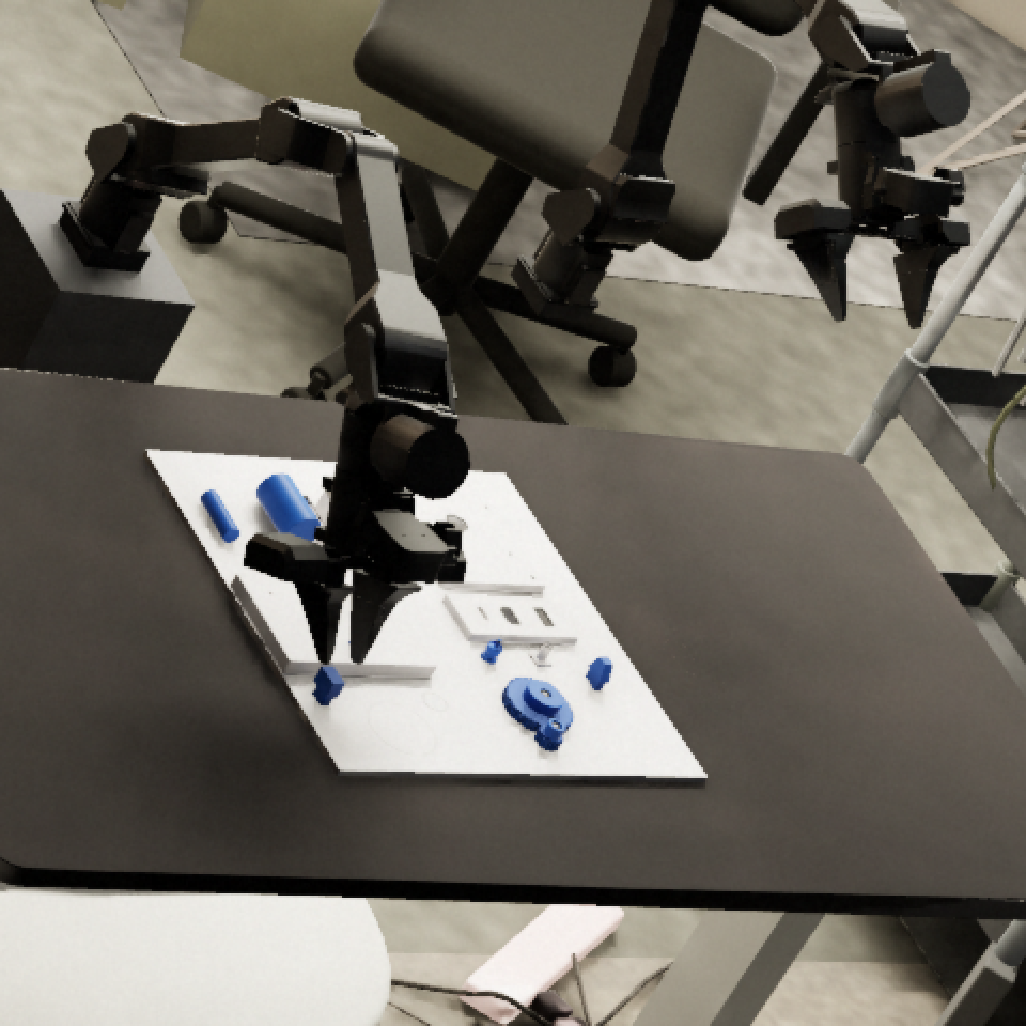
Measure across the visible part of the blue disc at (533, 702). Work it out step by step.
Real size ≈ 6.2 cm
Opposite edges: (506, 684), (569, 726)
Size in pixels = √((569 − 506)² + (726 − 684)²) = 76 px
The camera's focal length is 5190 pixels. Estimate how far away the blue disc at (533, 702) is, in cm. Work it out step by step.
Distance from the camera = focal length × real size / size in pixels = 5190 × 6.2 / 76 = 423.4 cm
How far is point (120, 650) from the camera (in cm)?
407.3
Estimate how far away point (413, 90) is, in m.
5.988
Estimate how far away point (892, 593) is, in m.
4.723
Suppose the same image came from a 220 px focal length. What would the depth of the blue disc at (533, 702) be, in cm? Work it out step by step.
Distance from the camera = focal length × real size / size in pixels = 220 × 6.2 / 76 = 17.9 cm
